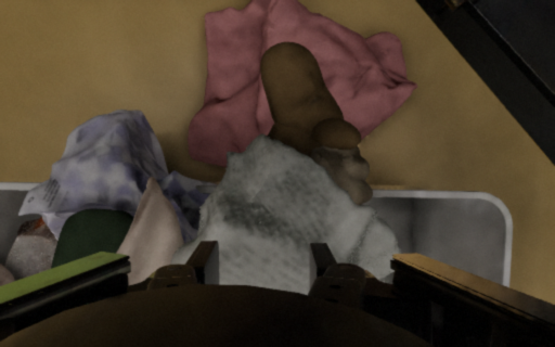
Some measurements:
1. what depth is the surface at <46, 264> at
Somewhere near 0.323 m.
2. For this image, determine the depth of the surface at <275, 156>.
Around 0.226 m.
3. From this vantage point, how far off is the surface at <278, 167>?
0.224 m from the camera.
